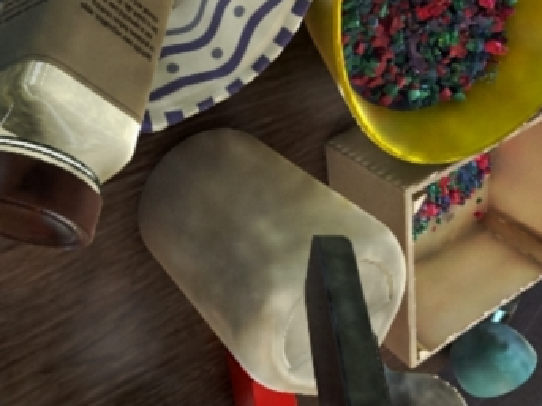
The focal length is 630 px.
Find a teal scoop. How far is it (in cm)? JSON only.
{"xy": [487, 345], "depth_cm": 46.7}
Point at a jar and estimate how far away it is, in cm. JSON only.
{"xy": [71, 38], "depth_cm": 17.8}
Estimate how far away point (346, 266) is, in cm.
11.2
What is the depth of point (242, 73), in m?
0.249
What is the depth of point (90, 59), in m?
0.182
